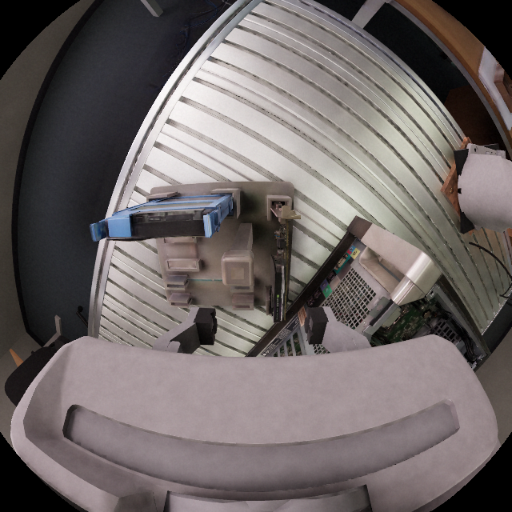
Where's the hard drive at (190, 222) relative to you, gripper frame, all three ways?
[A] left 5.5 cm, up 4.9 cm, forward 5.2 cm
[B] right 5.5 cm, up 4.9 cm, forward 5.2 cm
[C] left 5.5 cm, down 4.9 cm, forward 5.2 cm
[D] right 5.5 cm, down 4.9 cm, forward 5.2 cm
[A] left 5.5 cm, up 4.9 cm, forward 5.2 cm
Is the pointing axis of your fingers within 3 cm of the graphics card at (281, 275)?
[A] Yes
[B] No
[B] No
Camera view: the spot at (238, 239) left or right of the gripper?
[A] left
[B] right
[A] left
